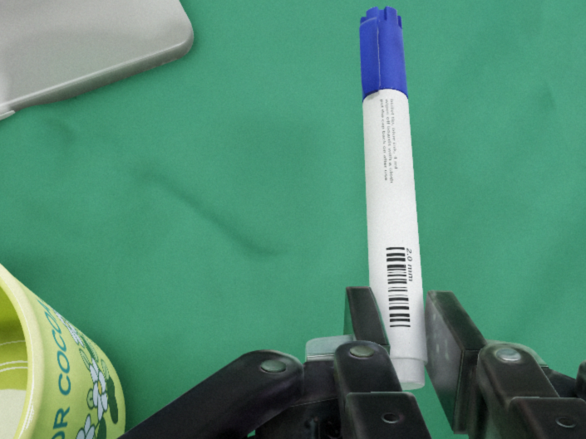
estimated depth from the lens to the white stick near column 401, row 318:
16.2 cm
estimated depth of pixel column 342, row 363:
11.9 cm
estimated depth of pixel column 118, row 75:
29.1 cm
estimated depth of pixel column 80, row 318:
24.6 cm
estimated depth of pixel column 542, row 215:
26.9 cm
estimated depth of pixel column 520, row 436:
9.8 cm
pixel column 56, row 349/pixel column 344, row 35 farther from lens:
pixel column 344, row 35
